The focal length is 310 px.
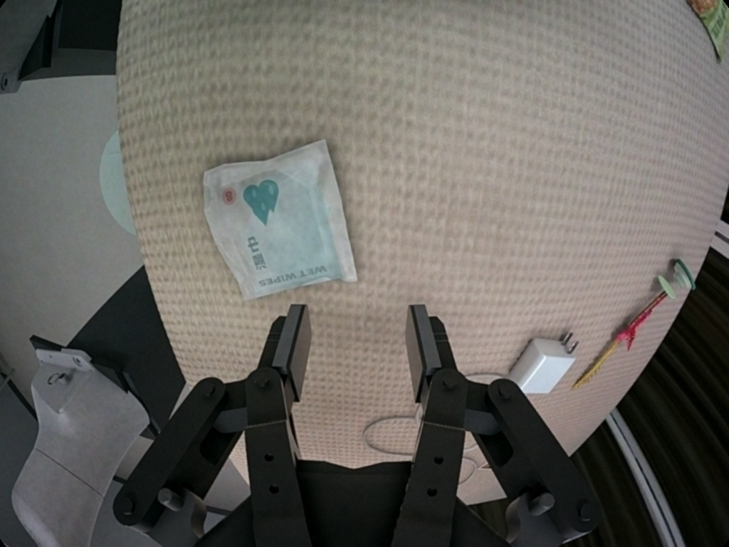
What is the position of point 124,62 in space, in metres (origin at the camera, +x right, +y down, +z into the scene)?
(-0.170, -0.149, 0.136)

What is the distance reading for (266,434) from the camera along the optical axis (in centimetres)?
7.2

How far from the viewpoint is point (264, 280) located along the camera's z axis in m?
0.21

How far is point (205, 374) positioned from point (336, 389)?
5.44 inches

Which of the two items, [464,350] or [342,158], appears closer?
[342,158]

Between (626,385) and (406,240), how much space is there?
17.02 inches

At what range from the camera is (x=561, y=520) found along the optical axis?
5.2cm

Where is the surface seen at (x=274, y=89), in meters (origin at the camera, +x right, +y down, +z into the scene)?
(-0.054, -0.111, 0.160)

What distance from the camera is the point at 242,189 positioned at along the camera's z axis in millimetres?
179

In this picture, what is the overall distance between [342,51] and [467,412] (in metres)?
0.19

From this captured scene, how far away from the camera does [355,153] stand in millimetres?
182

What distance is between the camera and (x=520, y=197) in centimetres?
19.6

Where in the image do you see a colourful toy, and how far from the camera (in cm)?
[667, 289], 21.5 cm

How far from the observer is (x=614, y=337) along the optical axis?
0.27 metres

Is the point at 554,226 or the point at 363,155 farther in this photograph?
the point at 554,226

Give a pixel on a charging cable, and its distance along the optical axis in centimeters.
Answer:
(370,425), 31.8 centimeters

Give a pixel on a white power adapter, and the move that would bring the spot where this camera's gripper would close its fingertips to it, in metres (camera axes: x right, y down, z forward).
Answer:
[544, 376], offset (0.176, 0.076, 0.120)

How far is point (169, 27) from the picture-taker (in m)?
0.13

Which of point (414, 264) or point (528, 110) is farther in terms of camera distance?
point (414, 264)

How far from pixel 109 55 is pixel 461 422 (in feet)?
1.40
